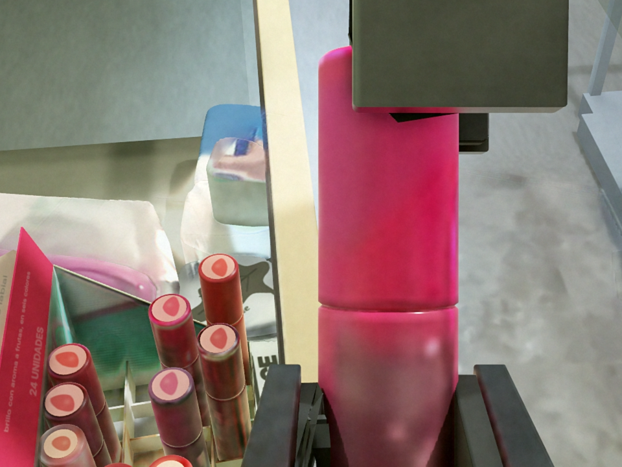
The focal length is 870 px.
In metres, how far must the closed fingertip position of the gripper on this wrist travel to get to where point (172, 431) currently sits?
0.239

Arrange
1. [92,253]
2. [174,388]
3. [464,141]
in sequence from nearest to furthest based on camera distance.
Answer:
[464,141] < [174,388] < [92,253]

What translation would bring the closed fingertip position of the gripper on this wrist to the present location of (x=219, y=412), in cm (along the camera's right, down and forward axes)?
(-4.7, 4.9, 25.5)

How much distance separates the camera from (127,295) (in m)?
0.384

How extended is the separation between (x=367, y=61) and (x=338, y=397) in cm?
3.9

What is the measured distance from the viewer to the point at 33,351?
0.326 metres

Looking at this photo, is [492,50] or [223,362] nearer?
[492,50]

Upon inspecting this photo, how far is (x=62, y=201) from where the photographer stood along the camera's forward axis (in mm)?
523

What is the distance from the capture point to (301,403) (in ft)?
0.327

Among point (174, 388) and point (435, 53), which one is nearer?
point (435, 53)

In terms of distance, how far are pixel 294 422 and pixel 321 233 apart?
22 millimetres

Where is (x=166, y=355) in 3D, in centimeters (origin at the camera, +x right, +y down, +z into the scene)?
(-6.0, 5.0, 36.2)

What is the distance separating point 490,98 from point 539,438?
0.118ft

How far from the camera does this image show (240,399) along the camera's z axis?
0.362m

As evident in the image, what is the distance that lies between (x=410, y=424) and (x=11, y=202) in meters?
0.468

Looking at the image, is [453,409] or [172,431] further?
[172,431]

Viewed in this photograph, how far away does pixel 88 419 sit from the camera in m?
0.326

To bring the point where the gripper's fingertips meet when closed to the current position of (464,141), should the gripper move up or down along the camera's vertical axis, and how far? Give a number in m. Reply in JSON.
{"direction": "up", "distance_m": 0.039}

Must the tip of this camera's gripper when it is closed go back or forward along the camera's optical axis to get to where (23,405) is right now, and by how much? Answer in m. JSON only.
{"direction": "forward", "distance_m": 0.199}

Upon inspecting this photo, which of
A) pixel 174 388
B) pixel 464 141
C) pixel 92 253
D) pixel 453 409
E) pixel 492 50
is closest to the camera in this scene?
pixel 492 50

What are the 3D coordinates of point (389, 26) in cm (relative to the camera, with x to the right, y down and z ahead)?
(0.7, -1.9, 8.1)

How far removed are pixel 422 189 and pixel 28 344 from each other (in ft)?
0.852

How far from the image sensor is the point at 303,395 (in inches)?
3.99

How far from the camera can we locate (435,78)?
3.20 inches

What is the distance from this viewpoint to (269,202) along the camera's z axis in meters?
0.524

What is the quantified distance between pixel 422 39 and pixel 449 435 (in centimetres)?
4.6

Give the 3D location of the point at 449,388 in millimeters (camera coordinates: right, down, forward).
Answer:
(16, 18, 100)
